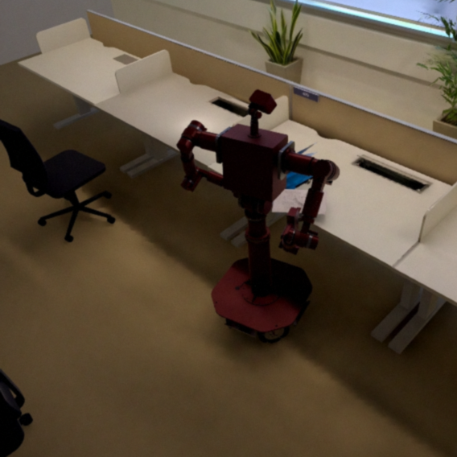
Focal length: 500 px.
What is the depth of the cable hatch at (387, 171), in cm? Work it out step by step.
Actual size ≈ 49.2 cm
Edge pixels: (356, 159), (427, 188)
Apparent size = sqrt((427 - 356)^2 + (188 - 159)^2) = 77 px
Depth = focal length * actual size / apparent size = 500 * 49.2 / 77 = 319.5 cm
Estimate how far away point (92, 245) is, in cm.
384.6
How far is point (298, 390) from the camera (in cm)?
281.9
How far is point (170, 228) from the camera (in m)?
3.947
